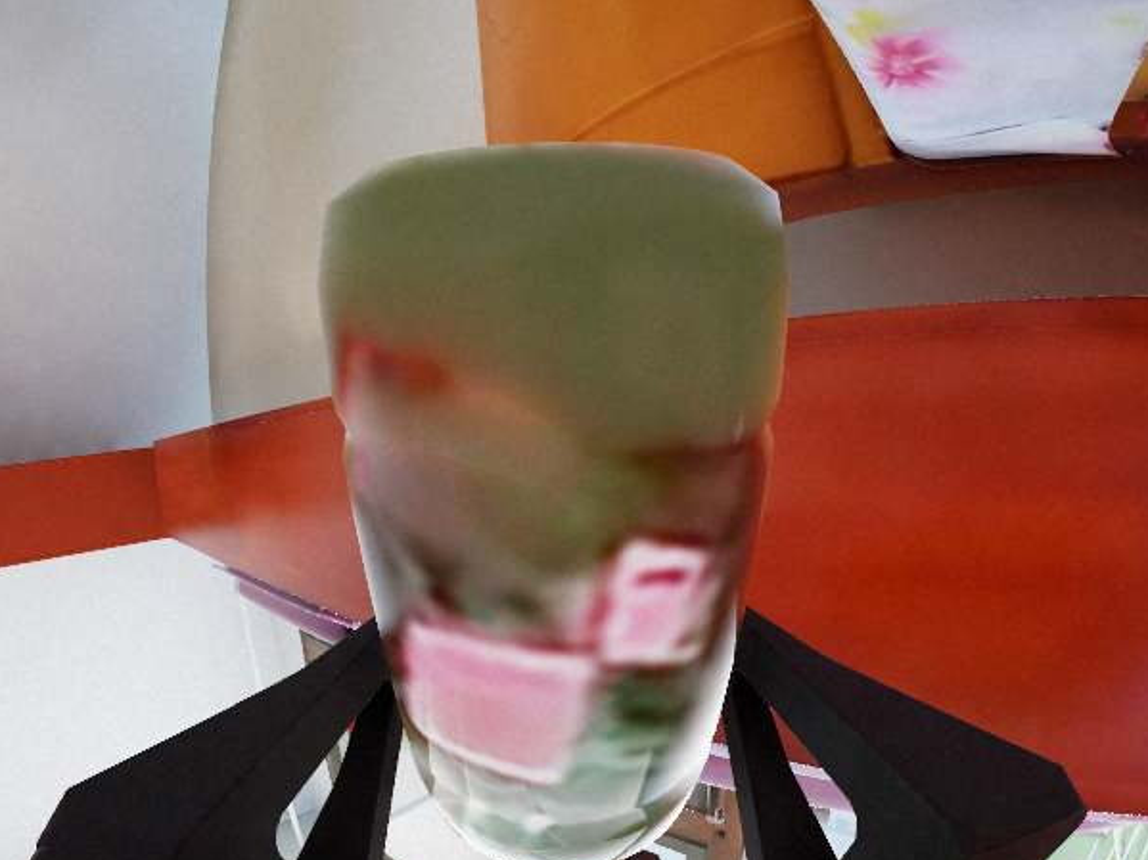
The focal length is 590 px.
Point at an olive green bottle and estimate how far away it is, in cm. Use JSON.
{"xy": [505, 493], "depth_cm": 6.1}
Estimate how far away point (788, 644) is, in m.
0.08
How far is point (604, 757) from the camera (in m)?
0.08
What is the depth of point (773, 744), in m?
0.09
